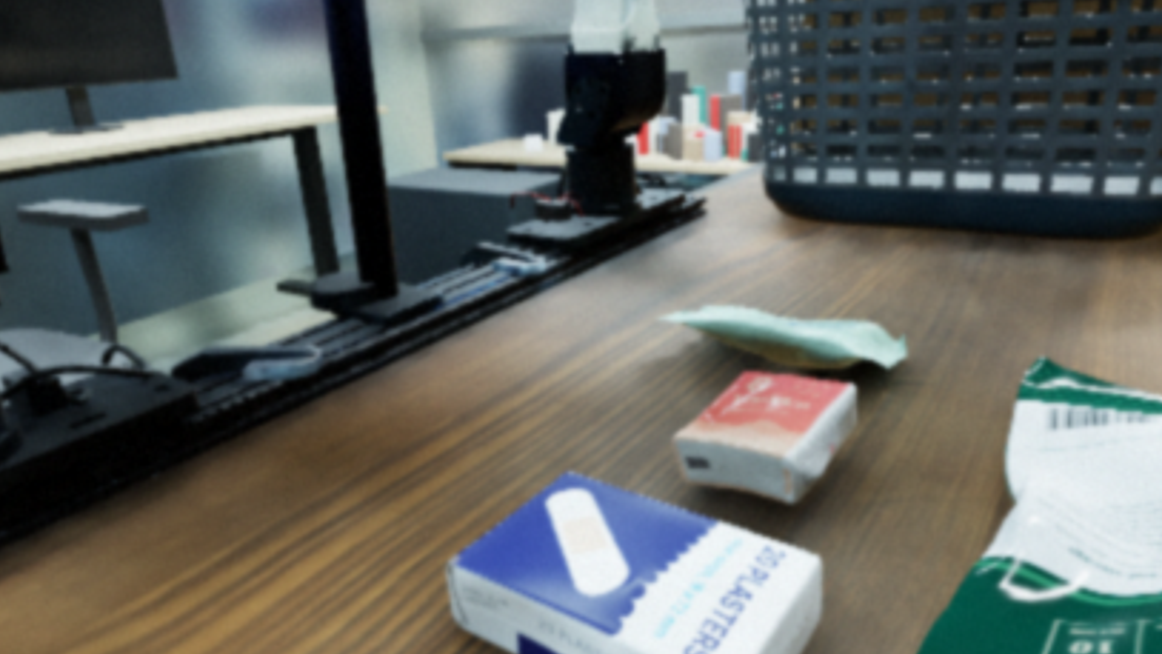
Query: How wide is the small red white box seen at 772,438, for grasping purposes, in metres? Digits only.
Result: 0.062
